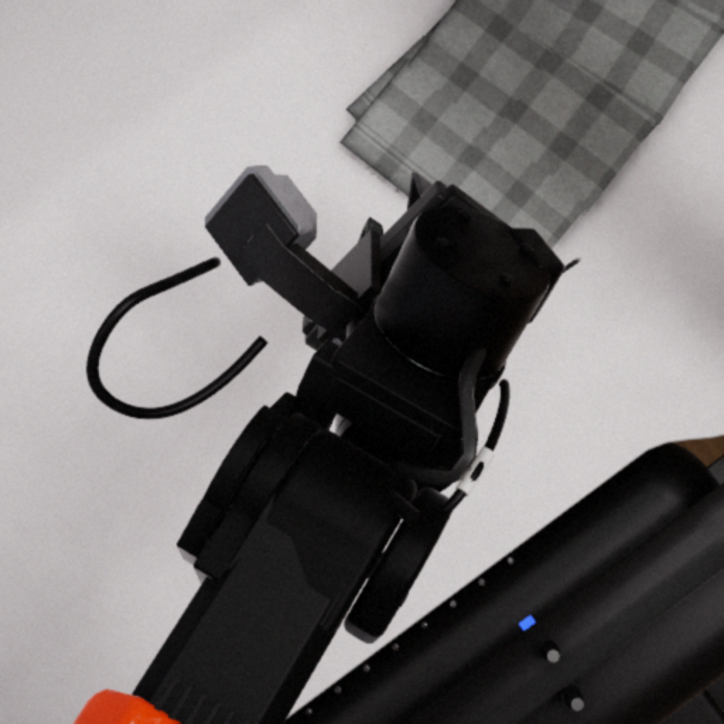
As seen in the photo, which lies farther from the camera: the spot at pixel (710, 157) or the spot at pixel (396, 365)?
The spot at pixel (710, 157)

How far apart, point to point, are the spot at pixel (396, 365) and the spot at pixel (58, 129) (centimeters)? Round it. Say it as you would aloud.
Thirty-nine centimetres

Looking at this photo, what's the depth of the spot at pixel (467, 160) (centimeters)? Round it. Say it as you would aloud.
Seventy centimetres

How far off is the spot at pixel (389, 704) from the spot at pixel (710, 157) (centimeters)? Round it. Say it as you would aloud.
Forty-two centimetres

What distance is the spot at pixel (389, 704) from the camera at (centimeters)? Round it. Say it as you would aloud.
Seventy-one centimetres

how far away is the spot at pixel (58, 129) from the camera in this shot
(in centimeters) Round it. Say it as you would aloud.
Seventy-one centimetres

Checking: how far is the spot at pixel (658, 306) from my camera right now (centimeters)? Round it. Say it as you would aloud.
Seventy centimetres

